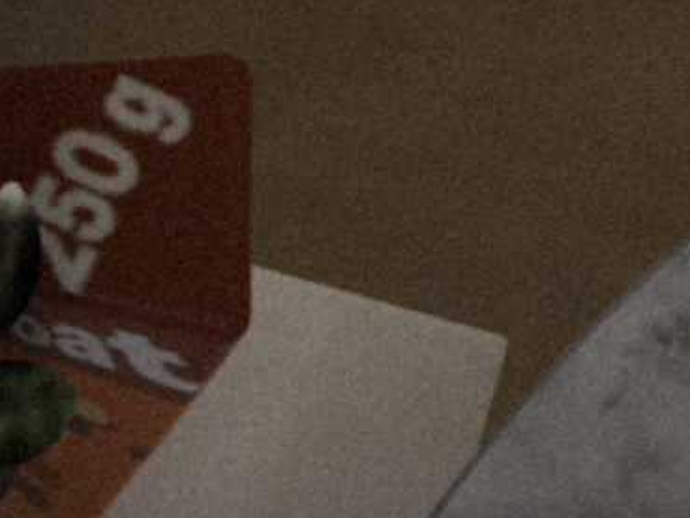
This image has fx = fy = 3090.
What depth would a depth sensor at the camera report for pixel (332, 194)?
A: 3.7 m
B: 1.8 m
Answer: B
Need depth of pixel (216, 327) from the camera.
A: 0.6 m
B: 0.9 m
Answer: B
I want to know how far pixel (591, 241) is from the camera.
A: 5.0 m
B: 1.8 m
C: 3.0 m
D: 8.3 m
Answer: B
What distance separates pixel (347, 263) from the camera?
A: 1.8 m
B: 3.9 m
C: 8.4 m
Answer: A
